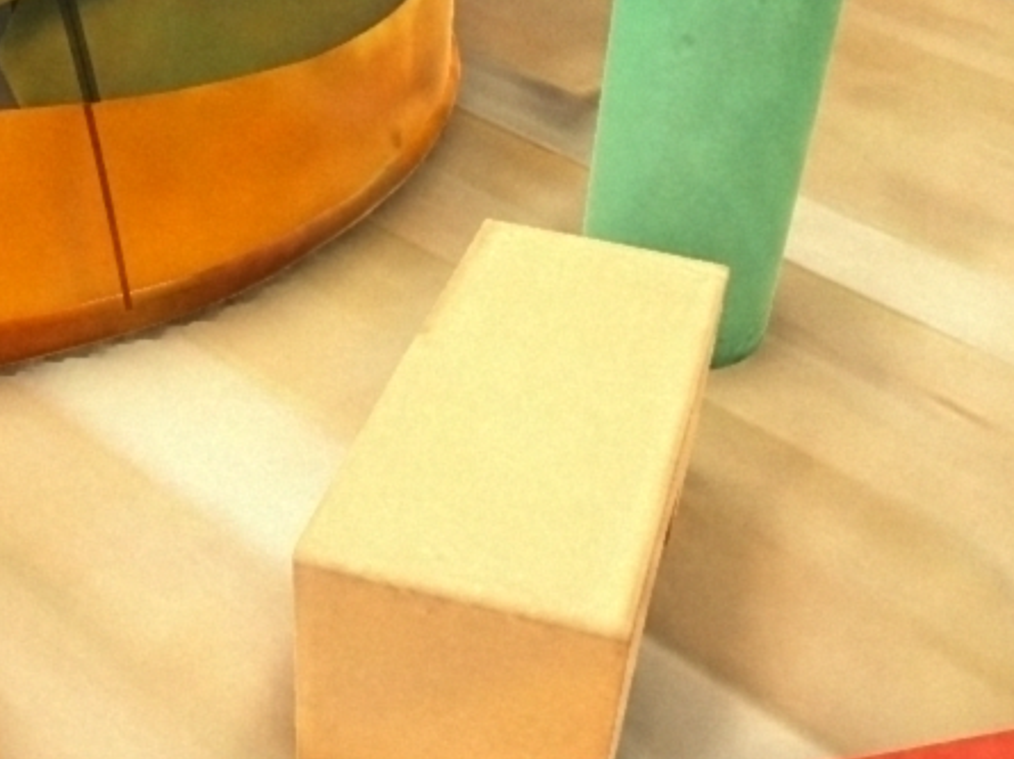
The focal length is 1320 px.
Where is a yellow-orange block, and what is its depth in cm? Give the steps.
Pixel: (445, 591)
Edge pixels: (333, 478), (658, 560)
Span in pixels = √((658 − 333)² + (560 − 478)²) = 335 px
True span ≈ 3.8 cm
Distance from the camera = focal length × true span ÷ span in pixels = 1320 × 3.8 ÷ 335 = 15.0 cm
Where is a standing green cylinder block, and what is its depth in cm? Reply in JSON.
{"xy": [691, 14], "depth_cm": 20.1}
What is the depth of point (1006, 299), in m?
0.273
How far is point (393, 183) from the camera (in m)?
0.274
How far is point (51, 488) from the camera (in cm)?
19.7
